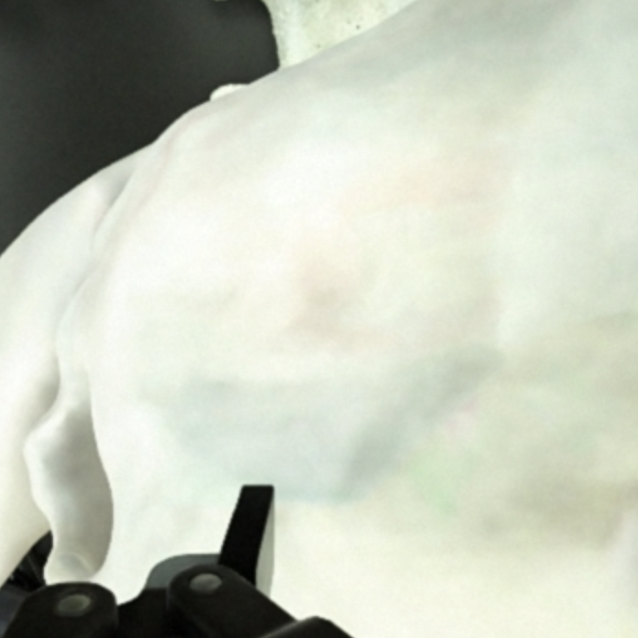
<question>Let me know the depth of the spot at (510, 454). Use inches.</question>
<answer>about 6.4 in</answer>
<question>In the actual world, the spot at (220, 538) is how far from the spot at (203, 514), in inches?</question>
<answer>about 0.3 in</answer>
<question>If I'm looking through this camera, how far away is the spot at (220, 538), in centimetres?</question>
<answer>about 19.0 cm</answer>
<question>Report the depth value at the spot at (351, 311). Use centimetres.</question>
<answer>about 21.0 cm</answer>
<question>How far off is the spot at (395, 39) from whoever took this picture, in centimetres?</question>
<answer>about 22.1 cm</answer>
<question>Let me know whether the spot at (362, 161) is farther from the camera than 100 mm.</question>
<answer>yes</answer>
